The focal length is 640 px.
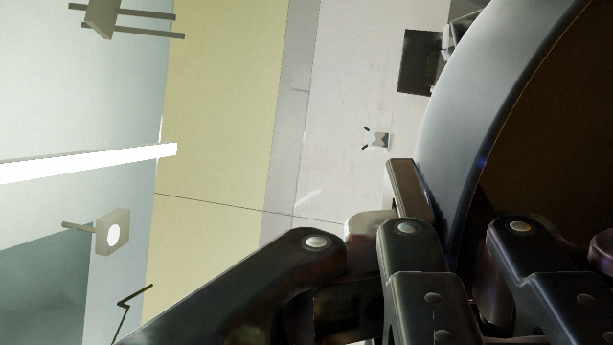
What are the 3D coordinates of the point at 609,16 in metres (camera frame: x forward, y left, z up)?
(0.196, -0.092, 0.047)

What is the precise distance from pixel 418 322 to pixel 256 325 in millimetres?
27

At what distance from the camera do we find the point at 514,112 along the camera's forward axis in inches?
7.87

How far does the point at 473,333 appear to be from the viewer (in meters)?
0.09

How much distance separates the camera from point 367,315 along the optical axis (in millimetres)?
124

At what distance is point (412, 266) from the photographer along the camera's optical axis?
0.370 ft

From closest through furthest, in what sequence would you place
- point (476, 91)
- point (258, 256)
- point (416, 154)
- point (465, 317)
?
1. point (465, 317)
2. point (258, 256)
3. point (476, 91)
4. point (416, 154)

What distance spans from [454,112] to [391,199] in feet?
0.09

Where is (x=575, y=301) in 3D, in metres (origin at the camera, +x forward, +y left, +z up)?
(0.097, -0.041, -0.020)

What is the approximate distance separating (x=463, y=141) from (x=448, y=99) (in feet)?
0.06

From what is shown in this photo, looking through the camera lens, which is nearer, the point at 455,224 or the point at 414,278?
the point at 414,278

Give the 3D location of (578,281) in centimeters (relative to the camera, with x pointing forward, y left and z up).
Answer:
(10.2, -4.3, -1.7)

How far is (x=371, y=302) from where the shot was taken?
0.12 metres

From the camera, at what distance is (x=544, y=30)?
12.2 centimetres

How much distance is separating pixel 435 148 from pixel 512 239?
0.114 ft

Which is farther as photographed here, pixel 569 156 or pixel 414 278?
pixel 569 156

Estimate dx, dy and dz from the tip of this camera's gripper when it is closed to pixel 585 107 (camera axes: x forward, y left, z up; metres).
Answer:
(0.034, -0.059, 0.026)

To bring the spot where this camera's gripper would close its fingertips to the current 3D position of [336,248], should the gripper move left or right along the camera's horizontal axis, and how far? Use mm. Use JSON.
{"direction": "left", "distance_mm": 25}

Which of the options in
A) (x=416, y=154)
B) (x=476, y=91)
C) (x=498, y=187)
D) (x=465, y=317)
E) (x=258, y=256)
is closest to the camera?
(x=465, y=317)

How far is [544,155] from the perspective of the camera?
0.21 metres

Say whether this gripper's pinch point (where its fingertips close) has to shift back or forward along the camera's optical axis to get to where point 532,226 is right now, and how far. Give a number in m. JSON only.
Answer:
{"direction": "back", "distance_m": 0.046}

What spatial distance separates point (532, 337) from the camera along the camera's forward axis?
0.330 feet

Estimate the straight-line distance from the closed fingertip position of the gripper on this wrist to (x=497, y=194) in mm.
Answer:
50

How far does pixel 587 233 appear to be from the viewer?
9.05 inches

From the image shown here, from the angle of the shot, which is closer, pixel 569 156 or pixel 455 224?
pixel 455 224

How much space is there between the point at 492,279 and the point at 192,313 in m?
0.06
